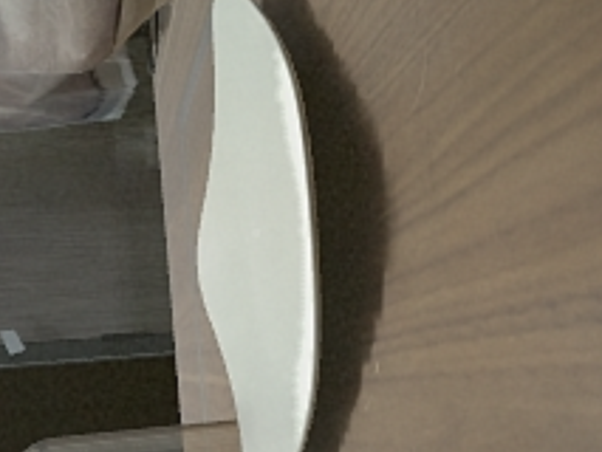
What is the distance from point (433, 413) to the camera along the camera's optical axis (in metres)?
0.208

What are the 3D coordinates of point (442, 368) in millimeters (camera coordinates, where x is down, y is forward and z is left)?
(40, 203, -38)

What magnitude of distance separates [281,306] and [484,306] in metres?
0.178

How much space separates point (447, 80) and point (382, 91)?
42mm

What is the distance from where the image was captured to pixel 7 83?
891mm

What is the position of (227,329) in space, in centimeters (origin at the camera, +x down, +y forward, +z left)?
(6.4, 43.4, 4.6)

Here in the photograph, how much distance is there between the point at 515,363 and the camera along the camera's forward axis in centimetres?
16.8

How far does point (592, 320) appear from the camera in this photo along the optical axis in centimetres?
14.4

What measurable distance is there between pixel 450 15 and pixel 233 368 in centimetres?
27.4

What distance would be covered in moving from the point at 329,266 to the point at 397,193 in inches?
2.83

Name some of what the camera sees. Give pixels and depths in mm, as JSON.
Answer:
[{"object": "white plate", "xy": [281, 258], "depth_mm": 346}]

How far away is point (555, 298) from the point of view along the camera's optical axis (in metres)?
0.155

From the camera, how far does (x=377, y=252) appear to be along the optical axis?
9.67 inches

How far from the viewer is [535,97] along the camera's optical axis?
162mm

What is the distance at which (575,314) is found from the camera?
0.488 feet
